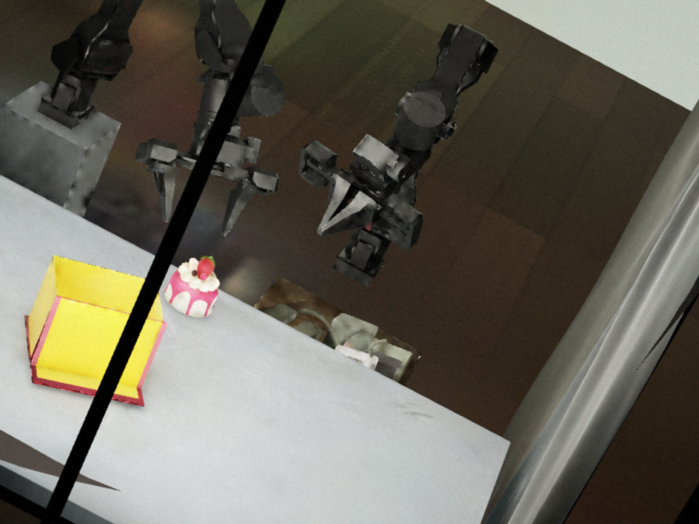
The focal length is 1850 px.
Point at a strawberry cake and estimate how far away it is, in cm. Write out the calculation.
Pixel: (203, 284)
Endpoints: (183, 313), (207, 256)
Size in pixels = √((207 - 183)² + (313 - 256)²) = 62 px
Actual size ≈ 8.3 cm
Distance = focal length × actual size / size in pixels = 1850 × 8.3 / 62 = 247.7 cm
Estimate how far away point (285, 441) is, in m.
2.320
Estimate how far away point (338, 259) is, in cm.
277.3
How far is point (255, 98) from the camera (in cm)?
241.8
